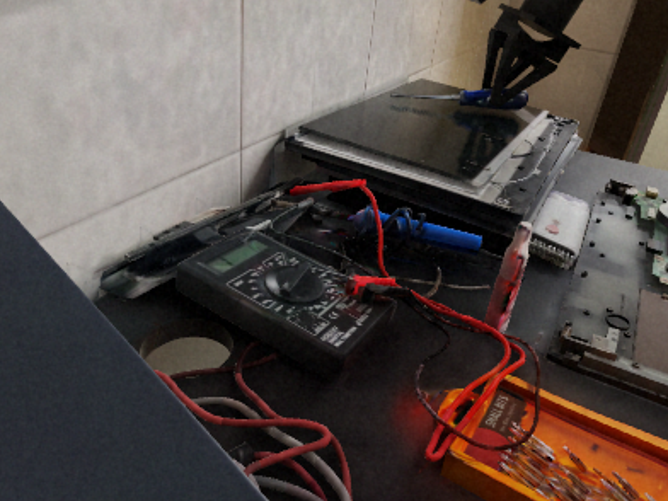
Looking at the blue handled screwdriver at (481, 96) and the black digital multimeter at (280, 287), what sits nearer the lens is the black digital multimeter.
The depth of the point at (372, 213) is 443 mm.
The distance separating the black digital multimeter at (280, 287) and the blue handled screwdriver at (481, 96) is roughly 428 mm.
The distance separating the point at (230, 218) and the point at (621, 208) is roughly 414 mm.
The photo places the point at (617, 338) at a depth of 361 mm.
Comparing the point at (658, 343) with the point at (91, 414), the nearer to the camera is the point at (91, 414).
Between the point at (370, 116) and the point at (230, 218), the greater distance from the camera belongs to the point at (370, 116).
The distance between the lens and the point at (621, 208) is 570 mm.
